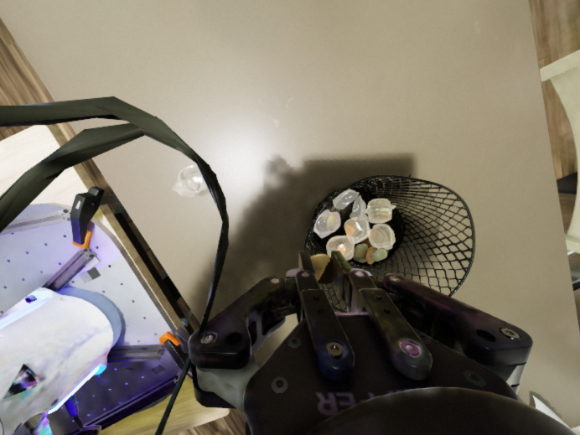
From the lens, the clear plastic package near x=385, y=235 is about 30.5 cm away.
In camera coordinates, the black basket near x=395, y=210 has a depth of 33.1 cm.
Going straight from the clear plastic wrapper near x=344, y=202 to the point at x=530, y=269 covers 36.1 cm.
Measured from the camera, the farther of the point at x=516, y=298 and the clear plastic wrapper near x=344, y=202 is the point at x=516, y=298.
